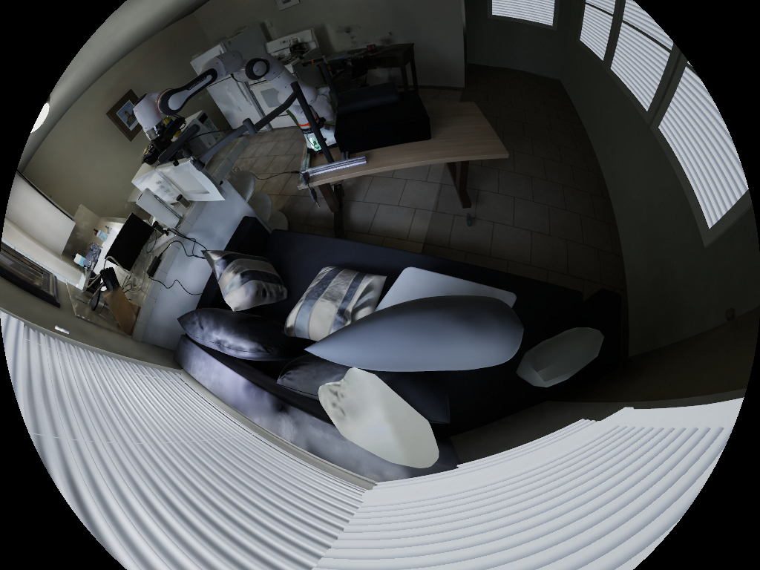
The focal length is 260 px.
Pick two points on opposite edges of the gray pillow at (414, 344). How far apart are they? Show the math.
Actual size: about 18.0 cm
Edge pixels: (413, 300), (415, 371)
Size in pixels = sqrt((415 - 413)^2 + (371 - 300)^2) = 71 px
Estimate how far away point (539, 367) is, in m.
0.61
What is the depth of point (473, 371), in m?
1.06
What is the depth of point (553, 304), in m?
1.09
